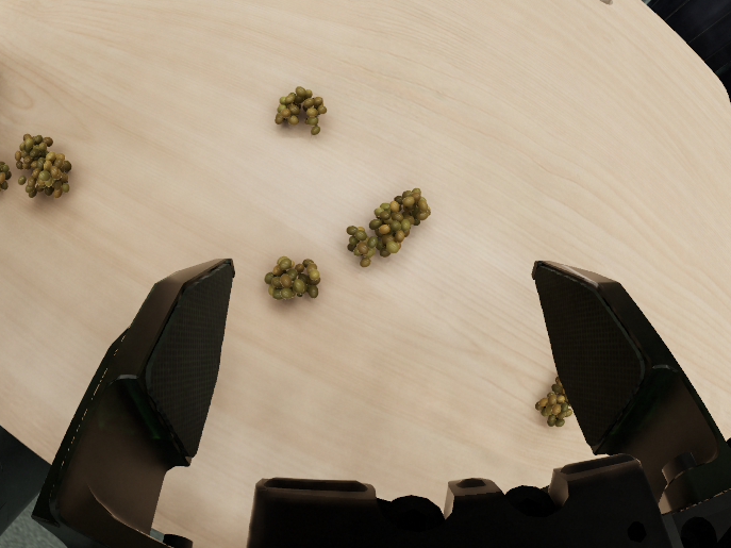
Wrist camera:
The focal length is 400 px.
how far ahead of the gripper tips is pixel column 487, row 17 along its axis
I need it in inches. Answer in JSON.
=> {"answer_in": 7.4}
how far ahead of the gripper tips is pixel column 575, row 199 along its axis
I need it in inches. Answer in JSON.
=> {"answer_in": 3.8}
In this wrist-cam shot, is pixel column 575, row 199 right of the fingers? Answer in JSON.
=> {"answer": true}
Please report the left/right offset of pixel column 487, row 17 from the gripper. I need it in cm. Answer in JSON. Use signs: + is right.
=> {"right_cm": 7.8}
